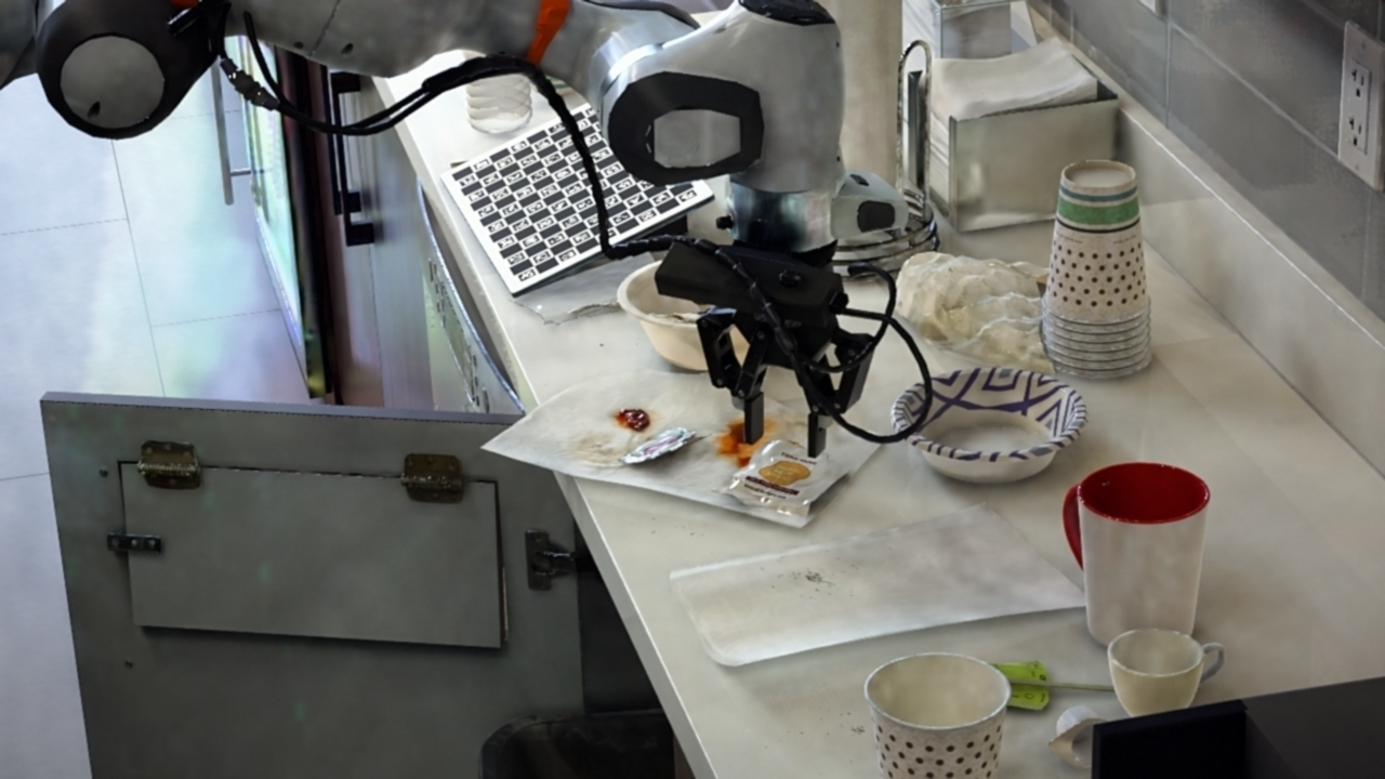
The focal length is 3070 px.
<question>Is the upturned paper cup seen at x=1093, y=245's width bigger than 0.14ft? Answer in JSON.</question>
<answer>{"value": true}</answer>
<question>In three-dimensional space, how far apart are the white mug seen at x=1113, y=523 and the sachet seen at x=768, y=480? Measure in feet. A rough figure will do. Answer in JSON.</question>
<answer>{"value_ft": 1}</answer>
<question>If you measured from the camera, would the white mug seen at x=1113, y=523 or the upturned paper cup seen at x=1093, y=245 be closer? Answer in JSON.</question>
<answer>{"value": "white mug"}</answer>
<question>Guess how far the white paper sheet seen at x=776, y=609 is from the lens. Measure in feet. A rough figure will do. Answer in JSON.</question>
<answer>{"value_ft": 7}</answer>
